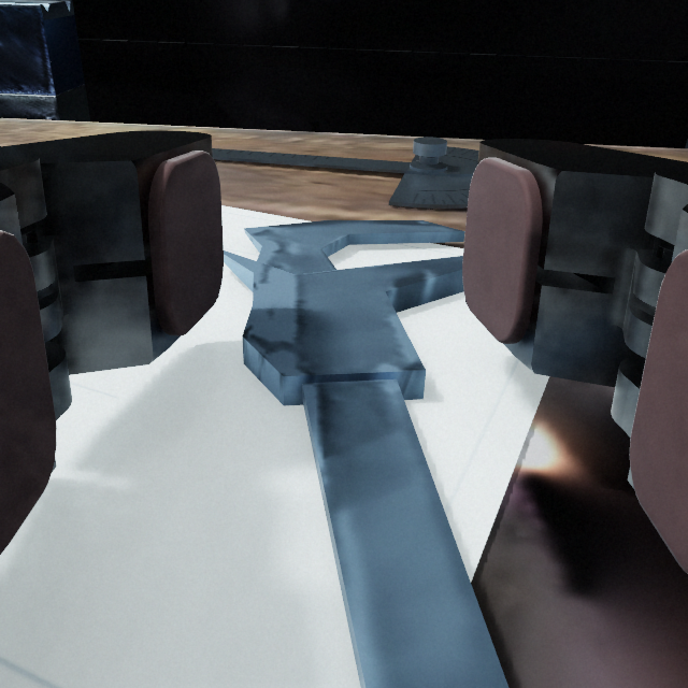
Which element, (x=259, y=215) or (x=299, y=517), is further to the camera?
(x=259, y=215)

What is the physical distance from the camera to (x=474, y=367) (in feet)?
0.521

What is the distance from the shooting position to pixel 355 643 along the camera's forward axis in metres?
0.089

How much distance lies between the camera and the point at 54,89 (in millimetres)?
398

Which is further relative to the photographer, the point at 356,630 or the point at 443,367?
the point at 443,367

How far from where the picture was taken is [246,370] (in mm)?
155

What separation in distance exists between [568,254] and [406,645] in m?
0.061

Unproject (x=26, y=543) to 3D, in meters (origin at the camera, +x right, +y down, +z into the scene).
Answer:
(-0.049, 0.031, 0.109)

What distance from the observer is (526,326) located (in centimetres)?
11.6

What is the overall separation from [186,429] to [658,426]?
0.291ft

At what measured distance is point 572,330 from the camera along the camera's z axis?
0.365ft

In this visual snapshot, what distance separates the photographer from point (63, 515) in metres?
0.114

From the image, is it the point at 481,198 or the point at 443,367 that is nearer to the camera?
the point at 481,198

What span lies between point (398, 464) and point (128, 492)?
0.046 metres

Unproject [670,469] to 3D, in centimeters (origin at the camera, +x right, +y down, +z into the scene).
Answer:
(3.3, 1.3, 7.2)

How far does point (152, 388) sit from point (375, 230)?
98mm

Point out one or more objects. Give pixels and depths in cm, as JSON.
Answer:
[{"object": "protractor", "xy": [434, 169], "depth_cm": 29.0}, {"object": "vernier caliper", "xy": [430, 632], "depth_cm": 9.0}]

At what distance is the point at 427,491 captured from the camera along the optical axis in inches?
4.45
